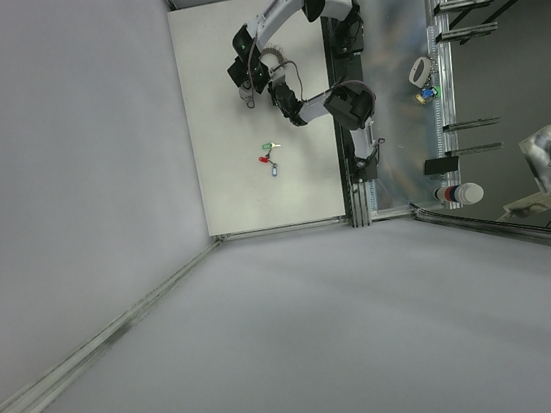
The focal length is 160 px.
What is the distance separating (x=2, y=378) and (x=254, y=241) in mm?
732

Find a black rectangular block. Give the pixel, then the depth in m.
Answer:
(442, 163), 0.808 m

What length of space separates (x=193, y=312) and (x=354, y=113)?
66.0cm

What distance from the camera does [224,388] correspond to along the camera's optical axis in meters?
0.216

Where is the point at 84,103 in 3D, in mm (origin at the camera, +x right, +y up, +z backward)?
(-426, 230, -367)

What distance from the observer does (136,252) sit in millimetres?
437

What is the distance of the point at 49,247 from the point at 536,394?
66.8 centimetres

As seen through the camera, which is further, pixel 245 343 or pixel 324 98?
pixel 324 98

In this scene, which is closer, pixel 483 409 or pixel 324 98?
pixel 483 409

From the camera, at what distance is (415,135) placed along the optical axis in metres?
0.815

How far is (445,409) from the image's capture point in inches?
6.57

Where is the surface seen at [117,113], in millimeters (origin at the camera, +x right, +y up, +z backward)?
(-428, 251, -445)

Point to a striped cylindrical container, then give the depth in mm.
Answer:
(465, 190), 683 mm

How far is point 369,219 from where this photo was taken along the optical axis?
2.800 ft

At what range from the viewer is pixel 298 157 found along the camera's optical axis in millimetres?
830

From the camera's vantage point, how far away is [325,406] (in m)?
0.183

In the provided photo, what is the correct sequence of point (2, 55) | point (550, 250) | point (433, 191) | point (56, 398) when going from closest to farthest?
point (56, 398) < point (2, 55) < point (550, 250) < point (433, 191)

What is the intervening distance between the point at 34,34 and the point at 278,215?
0.805m

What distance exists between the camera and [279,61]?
788 mm
